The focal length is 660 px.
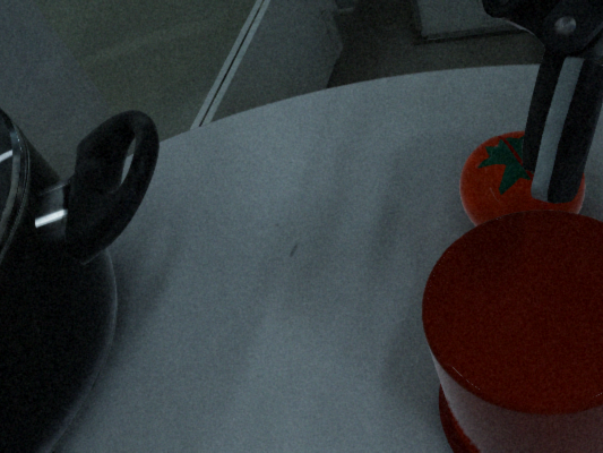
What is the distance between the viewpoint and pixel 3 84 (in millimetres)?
782

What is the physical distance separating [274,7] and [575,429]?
1.315 metres

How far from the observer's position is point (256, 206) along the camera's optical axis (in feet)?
1.371

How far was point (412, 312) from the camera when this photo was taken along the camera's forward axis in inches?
13.00

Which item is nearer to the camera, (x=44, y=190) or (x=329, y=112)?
(x=44, y=190)

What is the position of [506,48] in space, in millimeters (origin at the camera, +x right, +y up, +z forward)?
(480, 418, 1540)

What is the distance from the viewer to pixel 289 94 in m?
1.472

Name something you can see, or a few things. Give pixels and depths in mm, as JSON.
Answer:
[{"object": "black pot", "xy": [32, 330], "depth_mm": 309}]

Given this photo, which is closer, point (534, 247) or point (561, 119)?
point (561, 119)

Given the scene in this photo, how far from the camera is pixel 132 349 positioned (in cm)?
37.8

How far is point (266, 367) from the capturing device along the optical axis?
0.339m

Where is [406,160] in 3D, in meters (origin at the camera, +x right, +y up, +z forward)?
(0.064, 0.040, 0.398)

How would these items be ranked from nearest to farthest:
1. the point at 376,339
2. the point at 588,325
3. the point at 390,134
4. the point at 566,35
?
the point at 566,35, the point at 588,325, the point at 376,339, the point at 390,134

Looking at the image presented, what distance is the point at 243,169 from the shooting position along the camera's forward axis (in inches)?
17.53

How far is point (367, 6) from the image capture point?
169.8 cm

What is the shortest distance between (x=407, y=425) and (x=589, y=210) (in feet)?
0.470

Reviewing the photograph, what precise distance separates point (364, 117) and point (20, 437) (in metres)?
0.275

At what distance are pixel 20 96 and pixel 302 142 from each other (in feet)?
1.674
